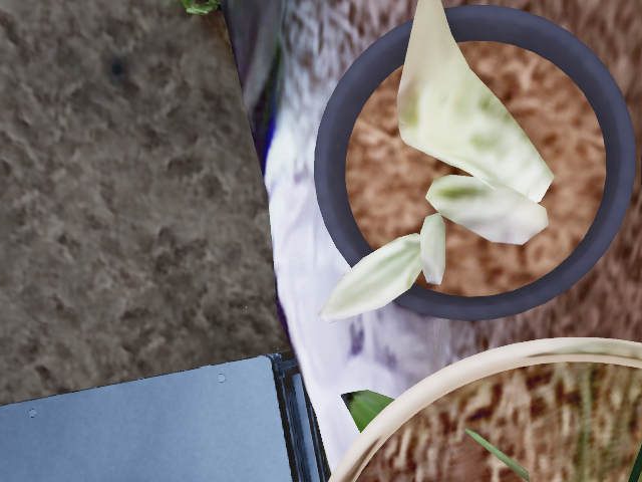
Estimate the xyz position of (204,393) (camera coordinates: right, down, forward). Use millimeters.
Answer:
(-130, 169, 845)

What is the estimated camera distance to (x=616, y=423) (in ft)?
0.78

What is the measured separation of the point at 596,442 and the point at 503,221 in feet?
0.34

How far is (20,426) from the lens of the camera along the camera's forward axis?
2.961ft

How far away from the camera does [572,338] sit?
241 mm

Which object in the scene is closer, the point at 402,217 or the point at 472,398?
the point at 472,398

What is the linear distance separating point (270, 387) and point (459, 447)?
59.1cm

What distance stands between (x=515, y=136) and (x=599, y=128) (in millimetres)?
36

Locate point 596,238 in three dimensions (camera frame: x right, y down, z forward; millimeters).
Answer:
(107, -1, 293)

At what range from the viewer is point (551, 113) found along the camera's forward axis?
0.32 m

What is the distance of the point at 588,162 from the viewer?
0.31m

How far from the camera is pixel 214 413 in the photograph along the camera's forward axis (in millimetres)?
840

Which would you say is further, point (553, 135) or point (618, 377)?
point (553, 135)

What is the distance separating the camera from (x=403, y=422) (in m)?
0.27

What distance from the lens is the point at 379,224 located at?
334 mm

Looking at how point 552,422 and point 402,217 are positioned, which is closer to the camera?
point 552,422

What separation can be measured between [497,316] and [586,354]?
5.7cm

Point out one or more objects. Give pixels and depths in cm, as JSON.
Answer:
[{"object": "pale green cutting", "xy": [437, 111], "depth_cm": 31.8}]
